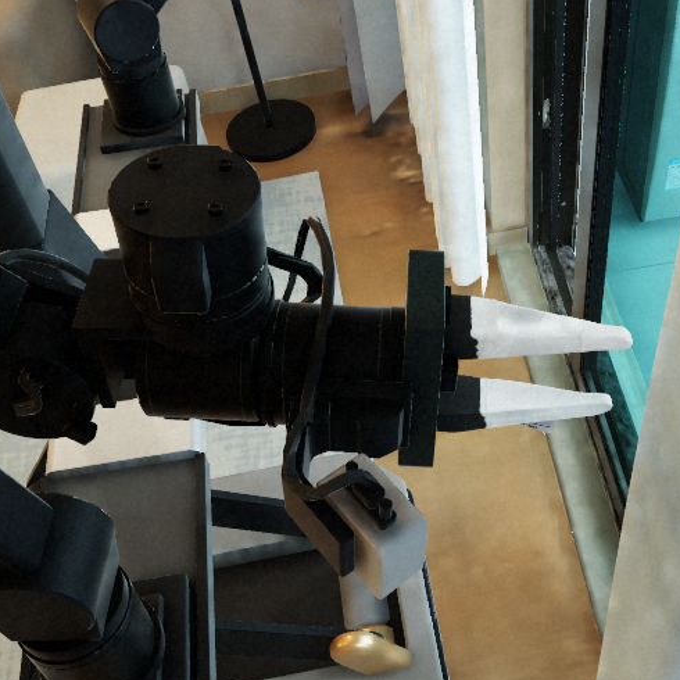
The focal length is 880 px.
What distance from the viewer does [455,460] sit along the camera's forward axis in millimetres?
1814

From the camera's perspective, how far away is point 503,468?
1.78m

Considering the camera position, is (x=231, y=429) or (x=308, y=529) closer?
(x=308, y=529)

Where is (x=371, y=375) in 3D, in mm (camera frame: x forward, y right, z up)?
(374, 14, -15)

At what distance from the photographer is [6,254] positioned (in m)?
0.41

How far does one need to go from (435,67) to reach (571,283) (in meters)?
0.65

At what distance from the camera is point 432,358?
1.179 ft

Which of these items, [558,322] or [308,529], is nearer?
[308,529]

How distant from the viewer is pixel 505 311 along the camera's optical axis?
375mm

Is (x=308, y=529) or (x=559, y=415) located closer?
(x=308, y=529)

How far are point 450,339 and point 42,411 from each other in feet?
0.60

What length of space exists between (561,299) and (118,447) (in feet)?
4.67

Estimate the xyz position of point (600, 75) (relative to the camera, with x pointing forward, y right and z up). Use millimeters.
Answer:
(1269, 380, 385)

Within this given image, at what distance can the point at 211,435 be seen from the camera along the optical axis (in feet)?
6.40

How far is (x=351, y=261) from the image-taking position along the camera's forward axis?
2.24 m

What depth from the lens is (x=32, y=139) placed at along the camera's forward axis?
202.8 centimetres

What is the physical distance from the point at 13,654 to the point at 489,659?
90.0 cm
